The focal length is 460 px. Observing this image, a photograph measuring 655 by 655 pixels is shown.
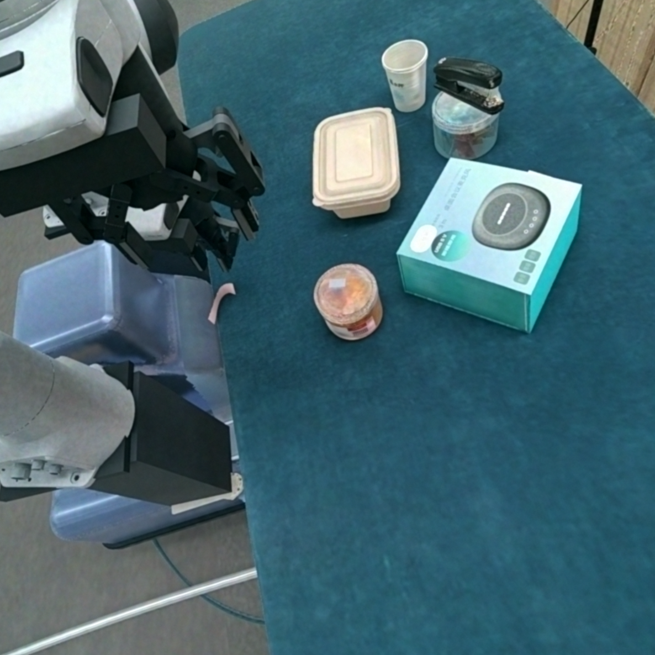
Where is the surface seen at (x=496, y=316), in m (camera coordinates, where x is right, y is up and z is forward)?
(0.215, 0.014, 0.590)

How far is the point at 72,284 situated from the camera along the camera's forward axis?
0.79 m

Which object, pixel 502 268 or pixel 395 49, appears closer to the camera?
pixel 502 268

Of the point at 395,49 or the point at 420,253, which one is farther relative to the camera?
the point at 395,49

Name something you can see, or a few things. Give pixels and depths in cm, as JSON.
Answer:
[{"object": "black stapler", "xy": [460, 78], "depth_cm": 66.6}, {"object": "white cup", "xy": [405, 64], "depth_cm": 79.9}, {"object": "clear round tub", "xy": [463, 142], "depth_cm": 70.1}]

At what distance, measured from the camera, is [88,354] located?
0.78 meters

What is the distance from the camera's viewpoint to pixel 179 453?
0.76 meters

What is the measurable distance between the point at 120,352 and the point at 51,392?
256mm

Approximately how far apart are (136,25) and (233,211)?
131 millimetres

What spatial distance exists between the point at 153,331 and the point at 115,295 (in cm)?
10.5

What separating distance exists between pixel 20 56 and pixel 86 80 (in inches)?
1.08

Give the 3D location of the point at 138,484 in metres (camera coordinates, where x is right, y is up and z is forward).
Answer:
(-0.312, -0.260, 0.753)

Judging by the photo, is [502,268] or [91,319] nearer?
[502,268]

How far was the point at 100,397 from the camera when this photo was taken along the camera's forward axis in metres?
0.62

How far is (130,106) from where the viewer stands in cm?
21.4

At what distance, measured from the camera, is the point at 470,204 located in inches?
22.69

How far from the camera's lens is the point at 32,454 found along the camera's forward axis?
0.57 meters

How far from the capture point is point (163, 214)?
18.11 inches
